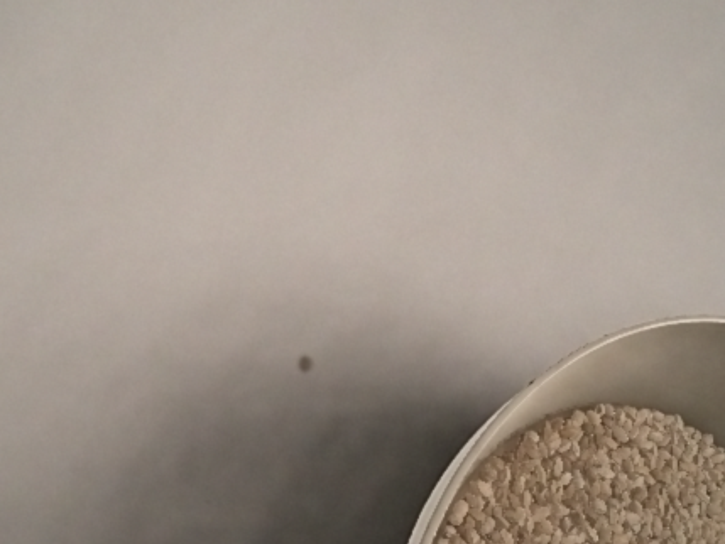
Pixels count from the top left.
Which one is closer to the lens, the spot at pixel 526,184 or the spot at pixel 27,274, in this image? spot at pixel 27,274
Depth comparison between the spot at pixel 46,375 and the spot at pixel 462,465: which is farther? spot at pixel 46,375
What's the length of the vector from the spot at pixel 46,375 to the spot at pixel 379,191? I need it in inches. 3.4
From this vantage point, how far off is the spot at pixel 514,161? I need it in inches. 7.5
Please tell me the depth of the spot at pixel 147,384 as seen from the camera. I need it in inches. 5.9
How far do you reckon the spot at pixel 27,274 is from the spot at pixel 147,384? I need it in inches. 1.3
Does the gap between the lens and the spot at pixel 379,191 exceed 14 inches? Nope.
